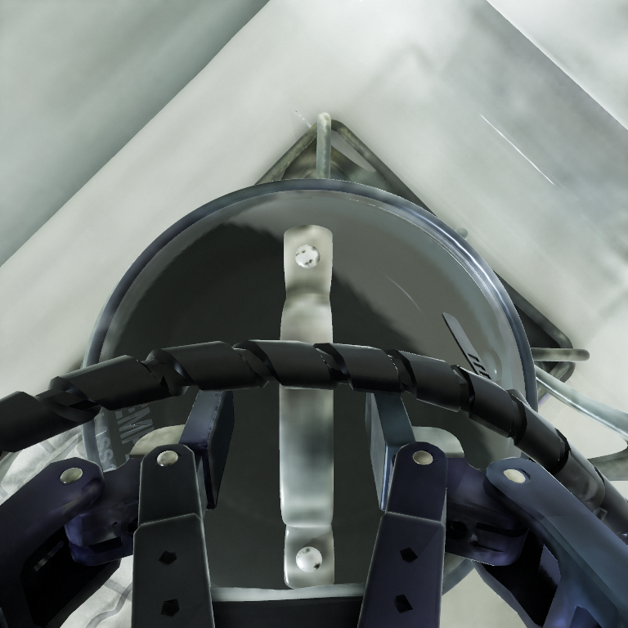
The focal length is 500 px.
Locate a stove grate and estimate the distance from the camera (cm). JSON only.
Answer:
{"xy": [276, 168], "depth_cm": 31.5}

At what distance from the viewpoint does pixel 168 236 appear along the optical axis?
0.604ft

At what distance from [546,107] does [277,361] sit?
242mm

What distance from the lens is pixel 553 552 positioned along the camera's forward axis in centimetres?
9.2

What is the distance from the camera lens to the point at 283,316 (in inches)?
5.93

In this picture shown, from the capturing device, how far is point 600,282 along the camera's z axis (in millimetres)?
308

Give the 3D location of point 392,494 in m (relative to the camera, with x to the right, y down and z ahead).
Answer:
(0.016, 0.036, 0.100)

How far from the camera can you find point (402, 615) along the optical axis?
7.3 cm

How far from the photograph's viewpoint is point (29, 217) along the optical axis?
1.124 feet

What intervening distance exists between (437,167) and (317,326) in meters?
0.209

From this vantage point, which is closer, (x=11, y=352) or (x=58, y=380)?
(x=58, y=380)

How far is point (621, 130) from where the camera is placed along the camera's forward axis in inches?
9.61

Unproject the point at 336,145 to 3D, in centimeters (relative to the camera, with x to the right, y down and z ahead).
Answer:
(1.4, -10.7, 31.8)

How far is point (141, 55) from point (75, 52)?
50 millimetres

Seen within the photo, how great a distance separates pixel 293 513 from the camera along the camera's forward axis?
145mm

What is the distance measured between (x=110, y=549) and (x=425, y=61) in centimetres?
30.3

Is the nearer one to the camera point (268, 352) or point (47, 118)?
point (268, 352)
